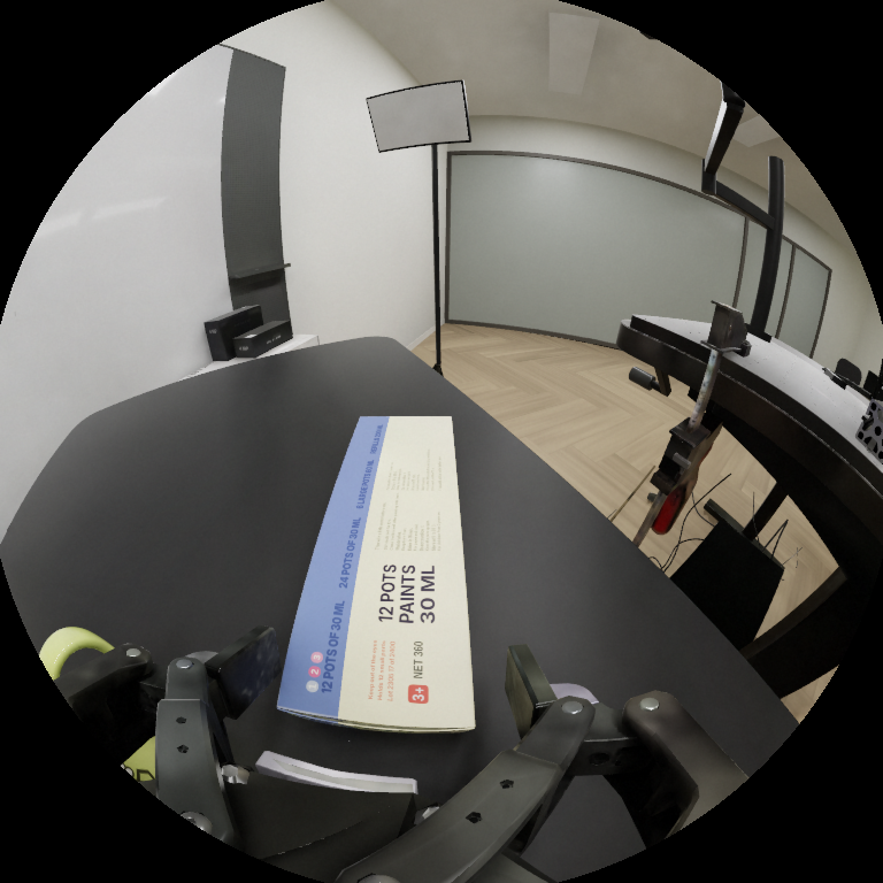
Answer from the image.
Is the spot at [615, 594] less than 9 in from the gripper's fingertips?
Yes.

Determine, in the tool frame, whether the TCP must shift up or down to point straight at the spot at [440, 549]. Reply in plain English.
In the end effector's frame, the vertical direction toward the spot at [440, 549] is up.

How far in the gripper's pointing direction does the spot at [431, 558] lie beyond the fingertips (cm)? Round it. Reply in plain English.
The gripper's remaining advance to be level with the spot at [431, 558] is 3 cm.

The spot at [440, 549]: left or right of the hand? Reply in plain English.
For alignment with the spot at [440, 549], the direction of travel is right.

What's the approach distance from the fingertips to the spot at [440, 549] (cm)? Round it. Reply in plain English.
To be level with the spot at [440, 549], the gripper must still advance 3 cm.

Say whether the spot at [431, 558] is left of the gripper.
No.

